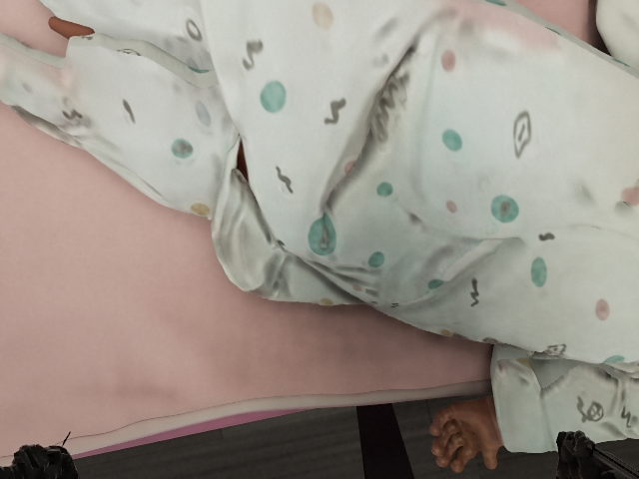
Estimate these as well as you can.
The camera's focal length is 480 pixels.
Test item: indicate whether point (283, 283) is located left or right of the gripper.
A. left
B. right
A
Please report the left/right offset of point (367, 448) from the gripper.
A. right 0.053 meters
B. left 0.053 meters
A
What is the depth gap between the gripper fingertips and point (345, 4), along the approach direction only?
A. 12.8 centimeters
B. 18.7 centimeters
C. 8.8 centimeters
B
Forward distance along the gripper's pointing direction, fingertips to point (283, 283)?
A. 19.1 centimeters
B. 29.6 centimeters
A
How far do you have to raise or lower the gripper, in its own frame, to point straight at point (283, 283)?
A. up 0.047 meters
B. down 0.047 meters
B
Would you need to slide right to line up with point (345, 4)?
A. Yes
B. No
A
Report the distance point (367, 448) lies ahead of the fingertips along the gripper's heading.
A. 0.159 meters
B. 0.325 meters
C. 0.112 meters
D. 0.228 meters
B
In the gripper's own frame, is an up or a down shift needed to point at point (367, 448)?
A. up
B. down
B
